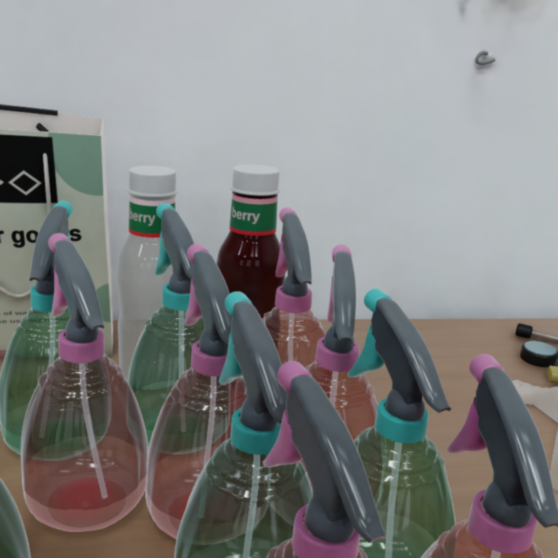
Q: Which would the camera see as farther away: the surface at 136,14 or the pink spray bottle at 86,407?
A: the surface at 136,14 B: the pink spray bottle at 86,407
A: A
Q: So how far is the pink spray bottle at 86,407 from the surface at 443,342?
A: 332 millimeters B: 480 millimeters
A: B
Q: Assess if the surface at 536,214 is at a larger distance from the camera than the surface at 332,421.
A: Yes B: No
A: A
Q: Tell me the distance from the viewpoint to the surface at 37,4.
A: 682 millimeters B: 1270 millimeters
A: A
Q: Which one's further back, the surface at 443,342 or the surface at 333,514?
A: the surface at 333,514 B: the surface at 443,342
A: B
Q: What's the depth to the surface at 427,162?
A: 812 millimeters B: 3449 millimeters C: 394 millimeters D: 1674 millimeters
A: A
